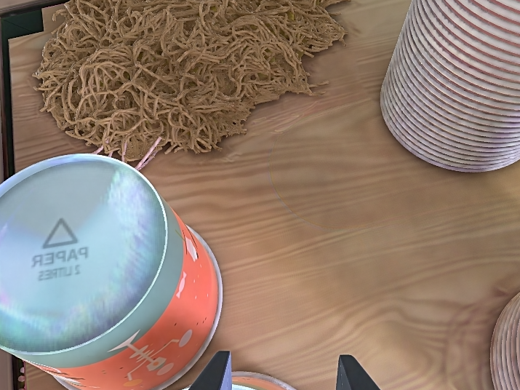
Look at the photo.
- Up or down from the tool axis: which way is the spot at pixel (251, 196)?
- down
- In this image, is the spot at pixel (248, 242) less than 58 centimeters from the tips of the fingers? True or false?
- true
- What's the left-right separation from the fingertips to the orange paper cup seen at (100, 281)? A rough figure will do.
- left 11 centimeters
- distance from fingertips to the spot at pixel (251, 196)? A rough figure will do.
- around 33 centimeters
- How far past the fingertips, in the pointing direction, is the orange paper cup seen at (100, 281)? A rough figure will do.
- around 14 centimeters
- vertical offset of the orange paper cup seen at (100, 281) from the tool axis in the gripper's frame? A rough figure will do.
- down 8 centimeters
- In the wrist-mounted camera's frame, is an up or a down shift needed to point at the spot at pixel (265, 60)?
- up
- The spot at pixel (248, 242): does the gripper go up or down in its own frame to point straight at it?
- down
